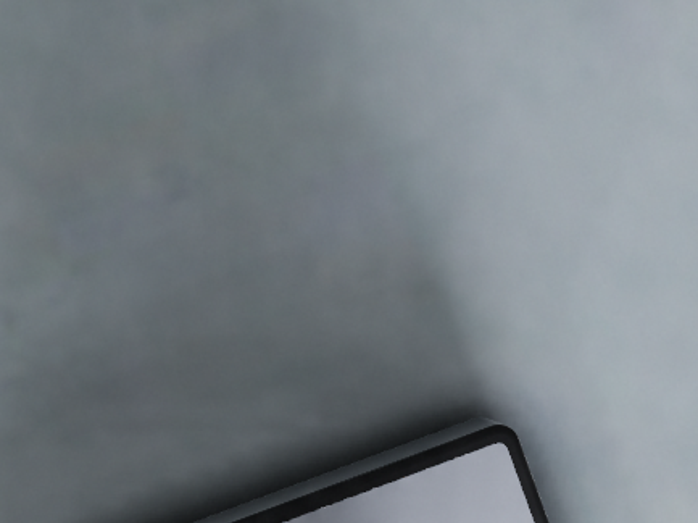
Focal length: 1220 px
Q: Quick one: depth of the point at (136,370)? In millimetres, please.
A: About 111 millimetres from the camera.
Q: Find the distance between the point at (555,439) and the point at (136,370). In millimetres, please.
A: It's about 39 millimetres.
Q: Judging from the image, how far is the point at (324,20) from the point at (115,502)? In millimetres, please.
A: Straight line: 49 millimetres.
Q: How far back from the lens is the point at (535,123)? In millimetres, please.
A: About 116 millimetres.
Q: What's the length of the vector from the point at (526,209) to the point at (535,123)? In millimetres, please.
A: Straight line: 8 millimetres.
